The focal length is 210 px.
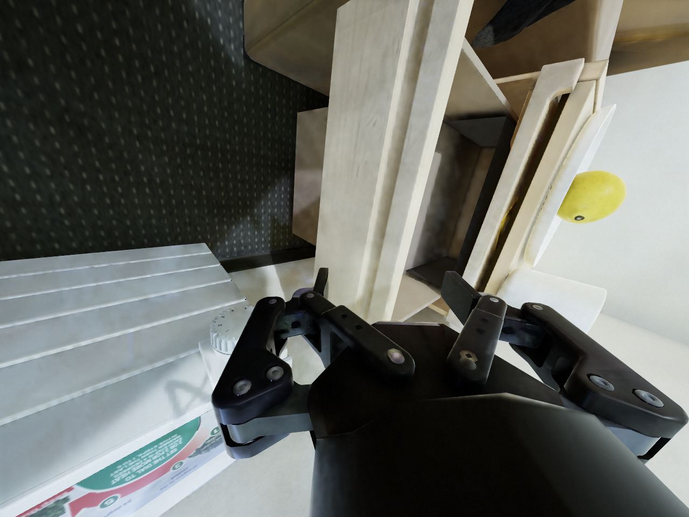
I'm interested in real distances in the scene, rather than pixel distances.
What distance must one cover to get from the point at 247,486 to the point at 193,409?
130 mm

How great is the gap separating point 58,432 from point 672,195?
130.3 centimetres

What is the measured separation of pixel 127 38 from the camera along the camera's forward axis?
44.7cm

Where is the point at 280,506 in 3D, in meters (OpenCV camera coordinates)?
(-0.068, 0.262, 0.224)

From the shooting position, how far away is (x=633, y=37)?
446mm

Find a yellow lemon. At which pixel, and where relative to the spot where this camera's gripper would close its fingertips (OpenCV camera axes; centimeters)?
[605,187], offset (29.2, -10.0, 8.8)

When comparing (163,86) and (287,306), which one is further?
(163,86)

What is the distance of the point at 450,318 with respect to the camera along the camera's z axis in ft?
1.288

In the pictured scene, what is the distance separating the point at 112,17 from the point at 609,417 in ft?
2.780

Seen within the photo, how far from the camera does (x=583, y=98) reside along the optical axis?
0.254 metres

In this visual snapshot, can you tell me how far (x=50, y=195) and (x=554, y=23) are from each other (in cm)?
95.7

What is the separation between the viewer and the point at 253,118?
2.124ft

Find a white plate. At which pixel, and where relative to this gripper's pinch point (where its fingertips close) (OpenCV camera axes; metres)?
(574, 163), offset (0.270, -0.135, 0.104)

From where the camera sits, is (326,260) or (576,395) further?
(326,260)

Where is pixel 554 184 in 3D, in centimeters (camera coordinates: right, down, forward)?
(29.2, -10.3, 29.4)

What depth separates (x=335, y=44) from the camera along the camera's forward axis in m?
0.226

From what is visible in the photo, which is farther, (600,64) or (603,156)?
(603,156)

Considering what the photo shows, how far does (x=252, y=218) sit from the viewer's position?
0.752m

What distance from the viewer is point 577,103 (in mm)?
258
